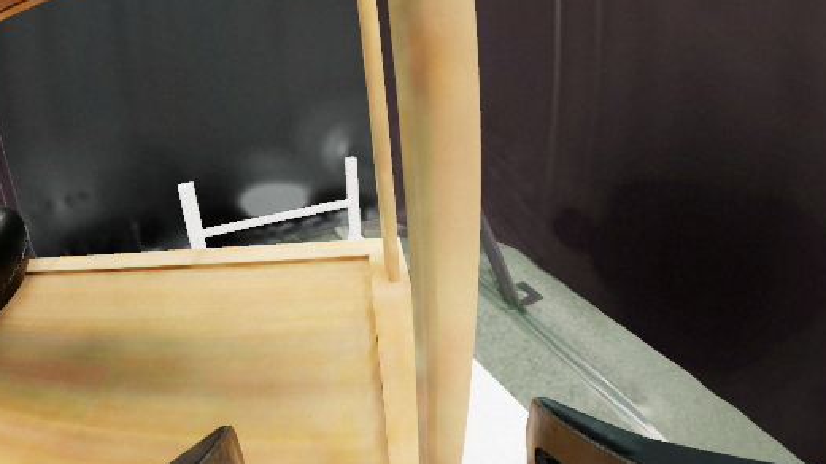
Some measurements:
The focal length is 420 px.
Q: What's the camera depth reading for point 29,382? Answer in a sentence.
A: Looking through the camera, point 29,382 is about 15.2 cm away.
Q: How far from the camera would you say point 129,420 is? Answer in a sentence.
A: From the viewpoint of this photo, point 129,420 is 14.0 cm away.
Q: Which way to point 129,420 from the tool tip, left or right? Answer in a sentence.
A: Horizontally, point 129,420 is offset from the gripper to the left.
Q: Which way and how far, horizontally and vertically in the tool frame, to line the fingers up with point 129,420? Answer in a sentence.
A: To center point 129,420 on the tool axis, the gripper moves 9.6 cm left and 3.9 cm down.
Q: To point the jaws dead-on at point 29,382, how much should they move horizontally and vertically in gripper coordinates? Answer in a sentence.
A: The alignment correction needed for point 29,382 in the tool frame is 16.4 cm left and 3.9 cm down.
